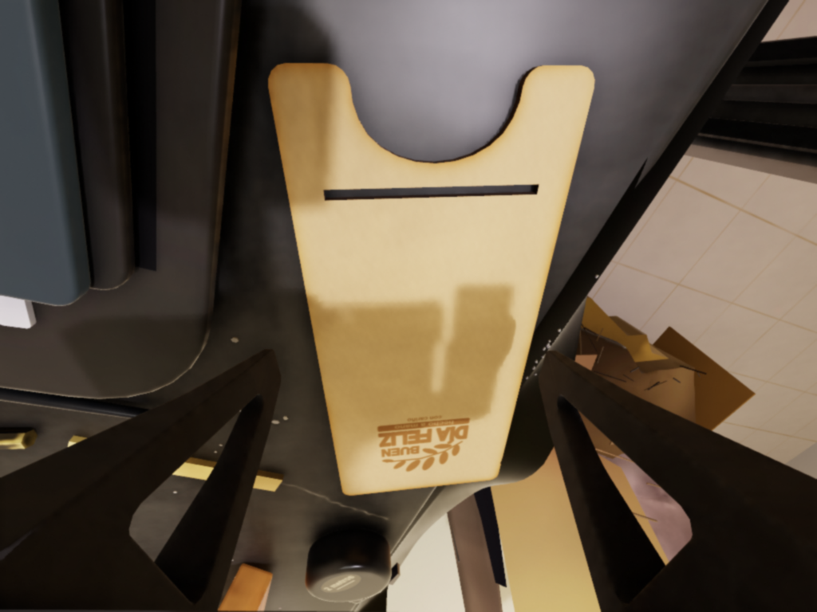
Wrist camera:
**Determine whether the gripper is lined up with the surface at column 303, row 98 to a tolerance of 5 cm.**
No

**Left or right: where is the large tan panel near column 457, row 347 relative to the jaws?**
Right

**The surface at column 392, row 41 closer than 21 cm to the fingertips?**
Yes

**State whether the surface at column 588, row 215 appears left or right of the gripper.**
Right

**Along the gripper's forward direction, how far do the fingertips have left to the large tan panel near column 457, row 347 in centimetres?**
1.7 cm

**Robot, how far forward along the gripper's pointing direction is the surface at column 588, row 215 from your fingertips in centimetres?**
2.6 cm

